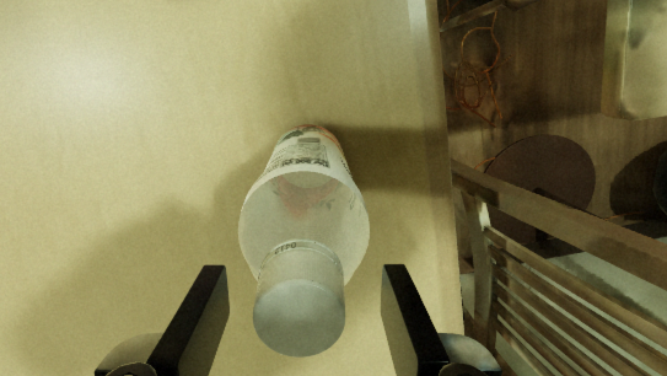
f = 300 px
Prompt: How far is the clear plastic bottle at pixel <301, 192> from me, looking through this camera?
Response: 127 mm.

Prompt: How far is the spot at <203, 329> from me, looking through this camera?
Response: 82 mm.

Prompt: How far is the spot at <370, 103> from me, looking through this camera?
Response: 277 mm.

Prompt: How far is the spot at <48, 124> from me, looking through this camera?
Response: 261 mm.

